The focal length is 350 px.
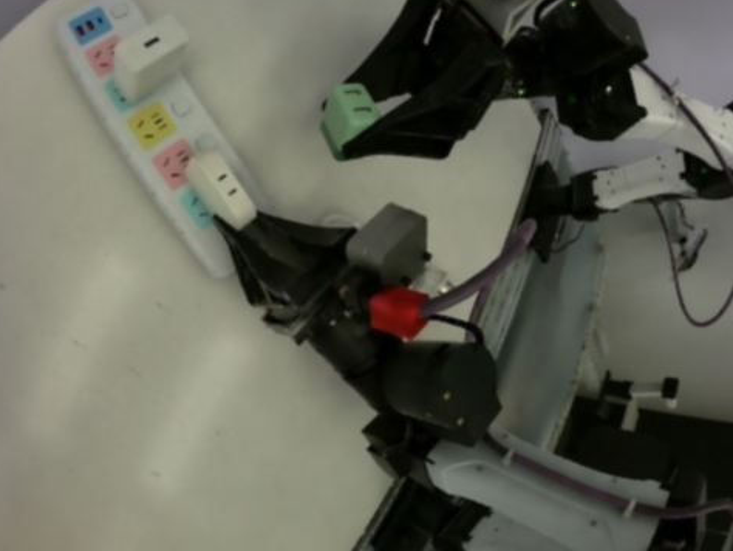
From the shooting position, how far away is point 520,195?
633 millimetres

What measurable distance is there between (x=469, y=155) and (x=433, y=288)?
238 mm

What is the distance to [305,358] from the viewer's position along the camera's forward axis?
0.36 metres

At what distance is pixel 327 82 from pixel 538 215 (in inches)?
18.73

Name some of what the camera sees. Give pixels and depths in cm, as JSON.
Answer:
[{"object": "white charger plug", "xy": [153, 53], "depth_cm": 18.6}, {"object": "green charger plug", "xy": [361, 110], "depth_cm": 22.4}, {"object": "white plug adapter", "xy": [225, 195], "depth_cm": 22.7}]

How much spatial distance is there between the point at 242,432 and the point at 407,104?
330 millimetres

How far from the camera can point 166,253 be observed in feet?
0.91

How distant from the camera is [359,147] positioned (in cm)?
23.9

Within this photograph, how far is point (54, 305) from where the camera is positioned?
21.5 cm

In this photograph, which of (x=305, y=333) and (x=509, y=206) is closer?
(x=305, y=333)

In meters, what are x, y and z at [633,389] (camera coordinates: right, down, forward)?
(1.003, 0.423, 1.016)

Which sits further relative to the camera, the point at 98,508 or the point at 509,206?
the point at 509,206

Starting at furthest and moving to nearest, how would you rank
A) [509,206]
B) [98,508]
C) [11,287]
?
1. [509,206]
2. [98,508]
3. [11,287]

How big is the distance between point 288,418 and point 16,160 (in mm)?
373

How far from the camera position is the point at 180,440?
282 millimetres

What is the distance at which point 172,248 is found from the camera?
28.1 centimetres

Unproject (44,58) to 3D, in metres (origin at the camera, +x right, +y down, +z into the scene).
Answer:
(-0.297, -0.202, 0.183)

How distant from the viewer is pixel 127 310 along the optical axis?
0.26 meters
